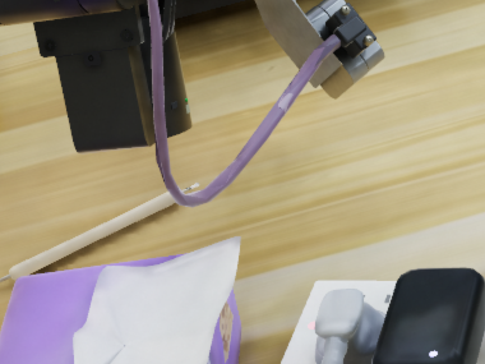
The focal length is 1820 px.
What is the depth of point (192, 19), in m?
1.122
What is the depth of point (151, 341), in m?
0.772
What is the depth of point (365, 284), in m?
0.842
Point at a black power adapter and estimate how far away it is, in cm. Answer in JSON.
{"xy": [420, 328], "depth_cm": 76.1}
